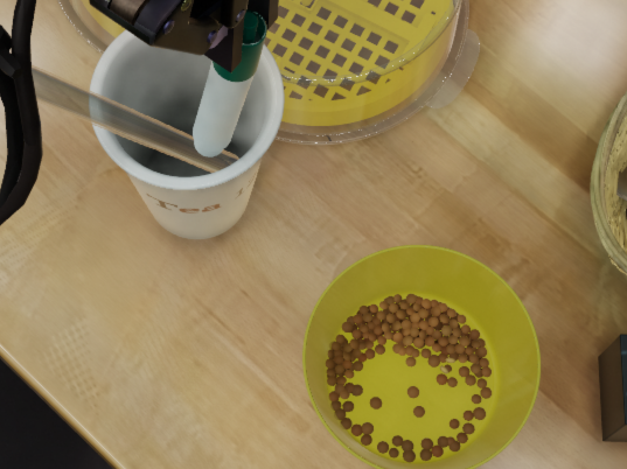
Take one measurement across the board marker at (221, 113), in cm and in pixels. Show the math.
Physical size ≈ 1.7 cm
Edge pixels: (199, 106), (238, 118)
Size in pixels = √((238 − 199)² + (118 − 106)²) = 41 px
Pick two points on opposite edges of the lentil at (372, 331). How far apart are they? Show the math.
Physical size ≈ 2.3 cm
Edge pixels: (356, 312), (384, 344)
Size in pixels = √((384 − 356)² + (344 − 312)²) = 43 px
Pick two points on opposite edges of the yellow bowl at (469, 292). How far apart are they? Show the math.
Physical size ≈ 12.1 cm
Edge pixels: (302, 357), (540, 357)
Size in pixels = 540 − 302 = 238 px
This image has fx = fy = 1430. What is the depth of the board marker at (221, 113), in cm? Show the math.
Distance = focal length × physical size ÷ size in pixels = 1430 × 1.7 ÷ 41 = 59.3 cm
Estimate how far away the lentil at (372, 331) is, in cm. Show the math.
Distance = focal length × physical size ÷ size in pixels = 1430 × 2.3 ÷ 43 = 76.5 cm
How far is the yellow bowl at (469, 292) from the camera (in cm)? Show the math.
Distance = focal length × physical size ÷ size in pixels = 1430 × 12.1 ÷ 238 = 72.7 cm
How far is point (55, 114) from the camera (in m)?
0.81
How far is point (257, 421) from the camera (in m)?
0.76
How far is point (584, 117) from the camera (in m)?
0.82
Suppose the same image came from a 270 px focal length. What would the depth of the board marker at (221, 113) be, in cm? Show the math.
Distance = focal length × physical size ÷ size in pixels = 270 × 1.7 ÷ 41 = 11.2 cm
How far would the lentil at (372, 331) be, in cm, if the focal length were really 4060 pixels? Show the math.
Distance = focal length × physical size ÷ size in pixels = 4060 × 2.3 ÷ 43 = 217.2 cm
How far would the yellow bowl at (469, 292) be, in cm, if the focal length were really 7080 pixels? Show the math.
Distance = focal length × physical size ÷ size in pixels = 7080 × 12.1 ÷ 238 = 359.9 cm
